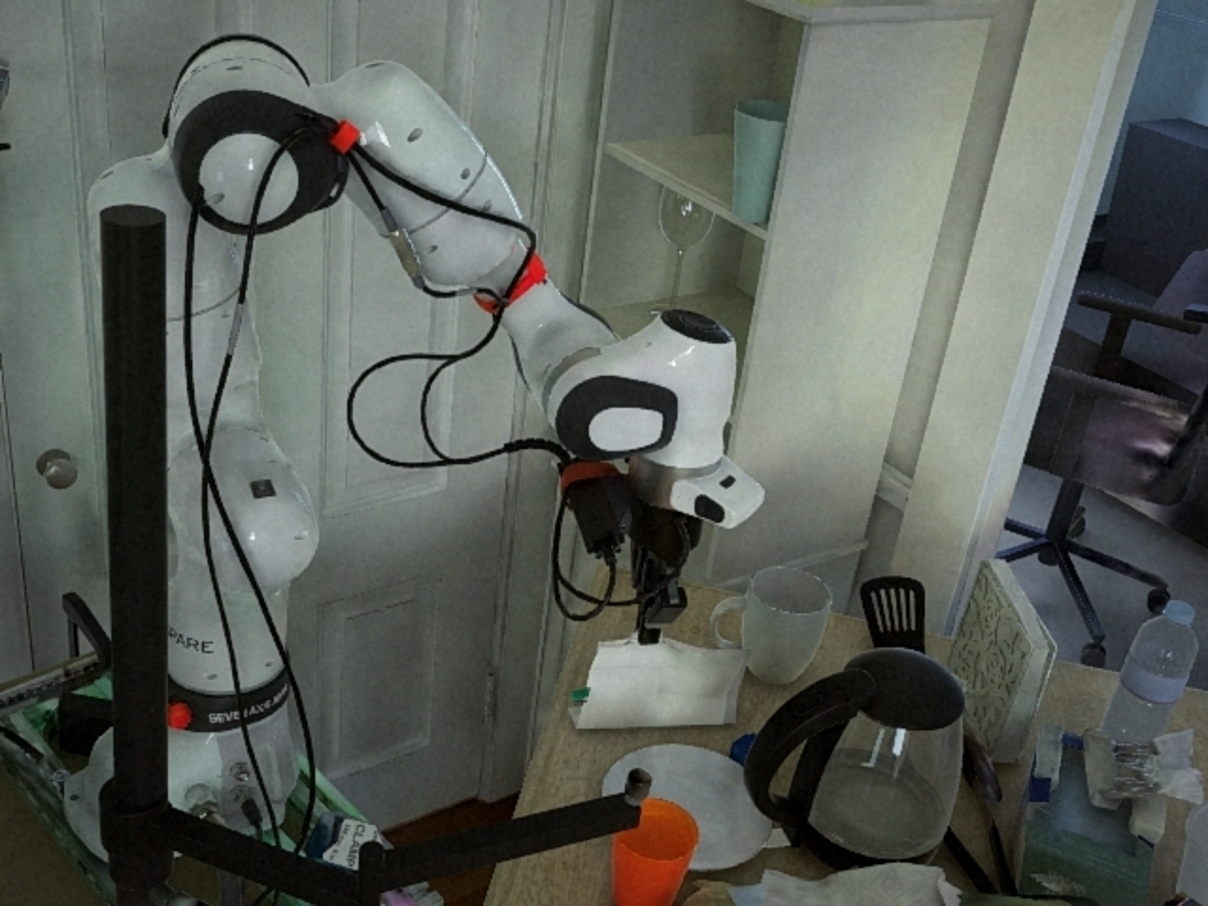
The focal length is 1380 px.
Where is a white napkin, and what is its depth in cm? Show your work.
Location: (659, 695)
Opposite edges: (588, 678), (741, 678)
Apparent size = 741 − 588 = 153 px
True size ≈ 16.8 cm
Distance from the camera = focal length × true size ÷ apparent size = 1380 × 16.8 ÷ 153 = 151.5 cm
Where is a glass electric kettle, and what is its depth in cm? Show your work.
Location: (857, 742)
Opposite edges: (747, 753), (962, 764)
Apparent size = √((962 − 747)² + (764 − 753)²) = 215 px
True size ≈ 20.1 cm
Distance from the camera = focal length × true size ÷ apparent size = 1380 × 20.1 ÷ 215 = 129.0 cm
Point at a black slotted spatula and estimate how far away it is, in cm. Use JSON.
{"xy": [878, 637], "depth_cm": 165.7}
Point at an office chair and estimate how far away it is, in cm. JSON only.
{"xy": [1067, 435], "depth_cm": 307.1}
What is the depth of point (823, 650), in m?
1.648
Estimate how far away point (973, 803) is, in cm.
144.8
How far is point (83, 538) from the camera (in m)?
1.902
